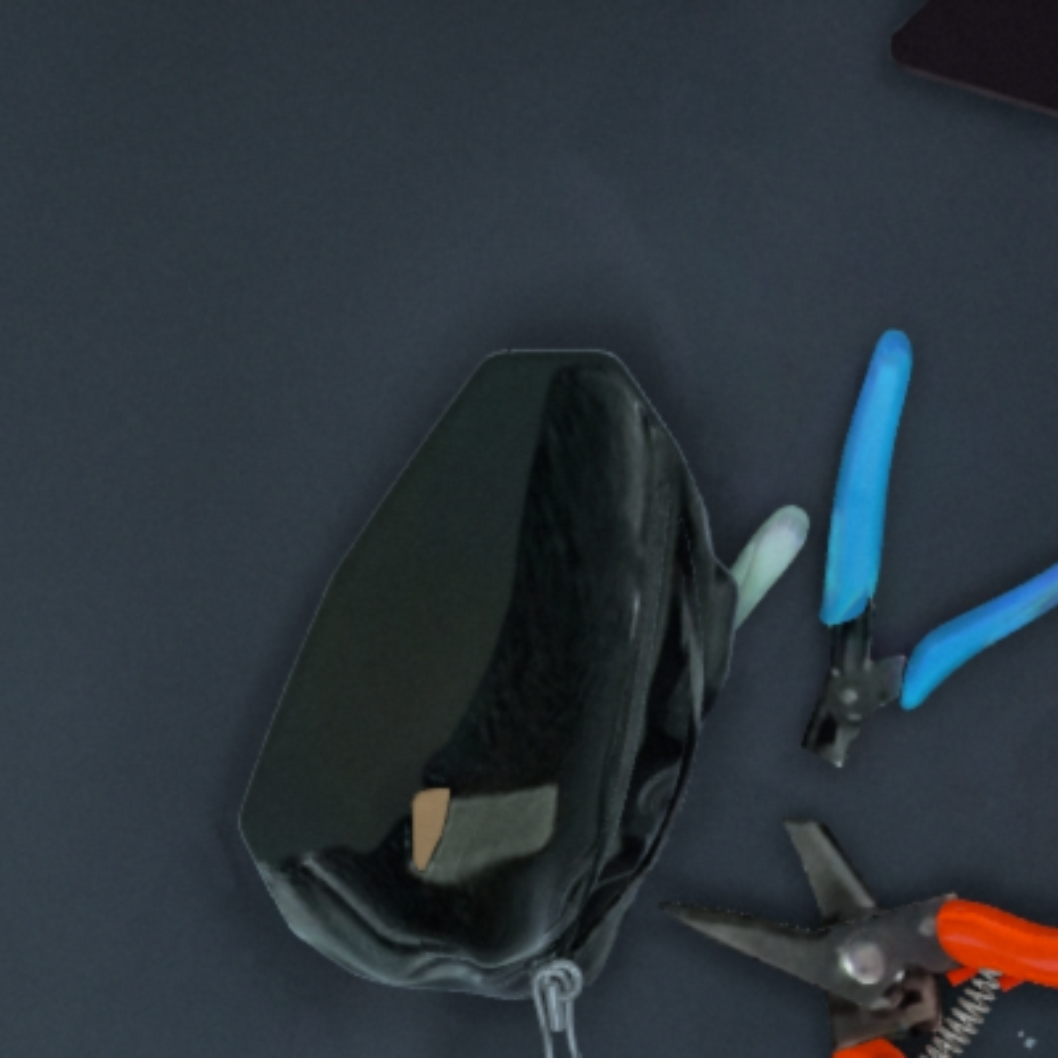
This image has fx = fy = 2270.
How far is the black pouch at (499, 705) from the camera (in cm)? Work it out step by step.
Real size ≈ 17.4 cm
Opposite edges: (387, 983), (632, 378)
Size in the image = √((632 - 387)² + (983 - 378)²) = 653 px
Distance from the camera = focal length · real size / size in the image = 2270 · 17.4 / 653 = 60.5 cm
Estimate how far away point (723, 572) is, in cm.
60.6
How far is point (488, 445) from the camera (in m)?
0.616
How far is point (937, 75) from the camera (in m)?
0.632
